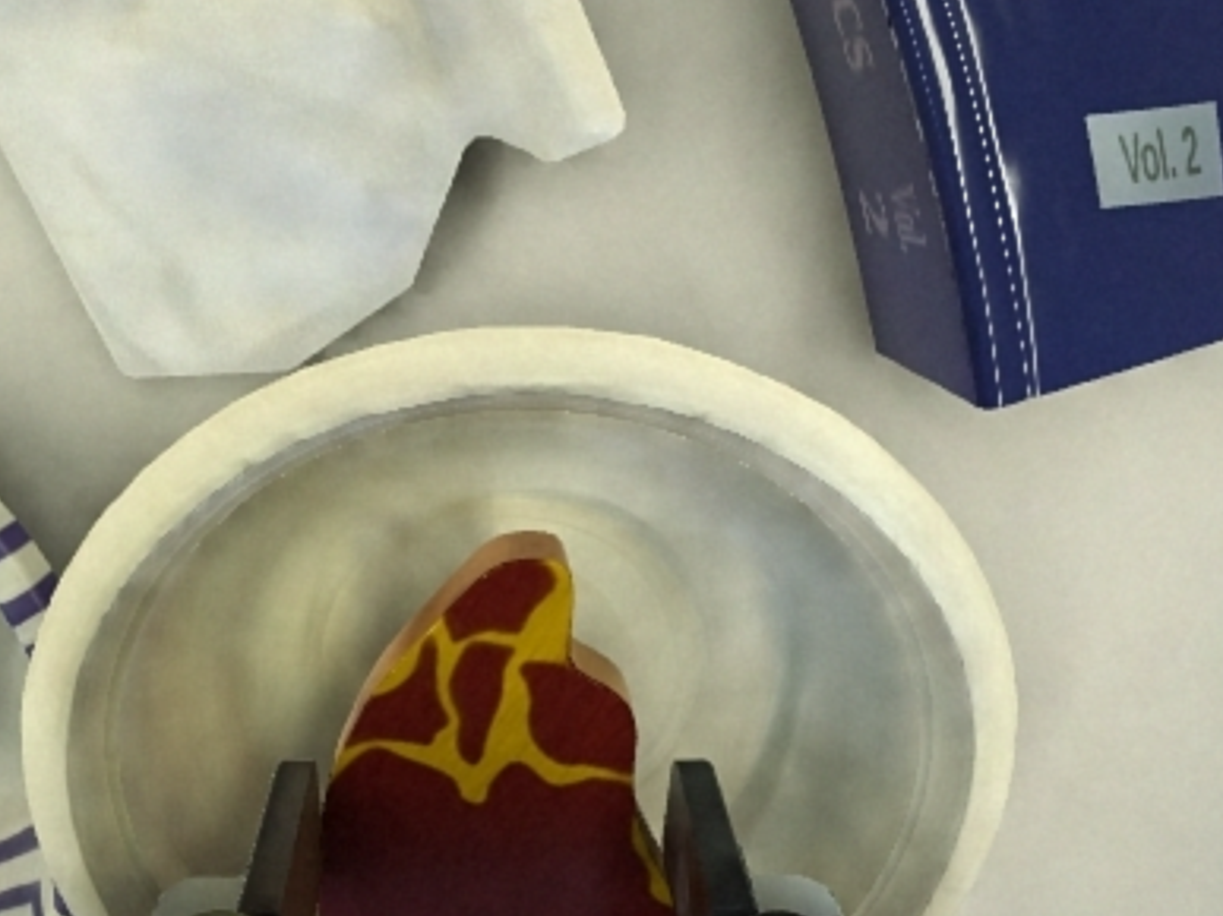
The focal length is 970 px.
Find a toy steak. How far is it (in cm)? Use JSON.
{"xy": [551, 844], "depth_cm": 15.4}
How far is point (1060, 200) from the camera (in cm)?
11.0
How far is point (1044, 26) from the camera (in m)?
0.100
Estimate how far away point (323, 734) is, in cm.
19.4
